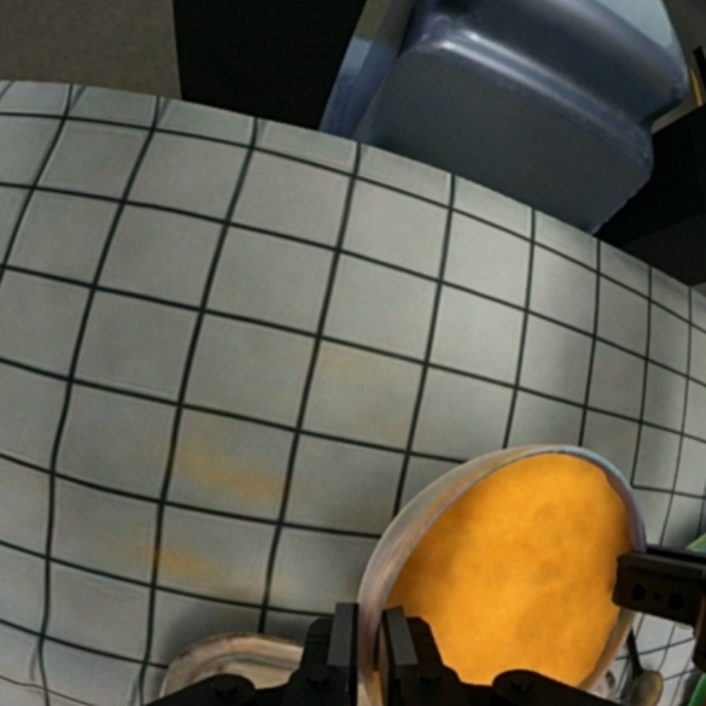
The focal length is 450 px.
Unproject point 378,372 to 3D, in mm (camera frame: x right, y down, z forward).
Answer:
(10, 8, 183)

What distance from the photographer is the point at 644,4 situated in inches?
10.18

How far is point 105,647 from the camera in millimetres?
139

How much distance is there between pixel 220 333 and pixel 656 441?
246 mm

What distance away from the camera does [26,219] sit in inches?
6.03

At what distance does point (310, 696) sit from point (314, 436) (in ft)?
0.368

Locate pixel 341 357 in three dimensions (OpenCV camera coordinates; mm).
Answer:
(-5, 2, 180)

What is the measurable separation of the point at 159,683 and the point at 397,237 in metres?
0.224

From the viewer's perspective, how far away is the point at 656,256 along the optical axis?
0.445 meters

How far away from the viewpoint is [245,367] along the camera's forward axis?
0.170 meters

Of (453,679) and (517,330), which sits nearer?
(453,679)

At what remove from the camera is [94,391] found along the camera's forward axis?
15.5cm

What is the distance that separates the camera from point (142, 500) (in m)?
0.153

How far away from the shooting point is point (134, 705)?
0.138m

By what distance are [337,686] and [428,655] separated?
2.9 centimetres

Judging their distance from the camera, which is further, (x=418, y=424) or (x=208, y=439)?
(x=418, y=424)

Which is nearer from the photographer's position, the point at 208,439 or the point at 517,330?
the point at 208,439

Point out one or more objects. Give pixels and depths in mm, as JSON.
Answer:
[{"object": "black spoon", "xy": [652, 683], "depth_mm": 200}]
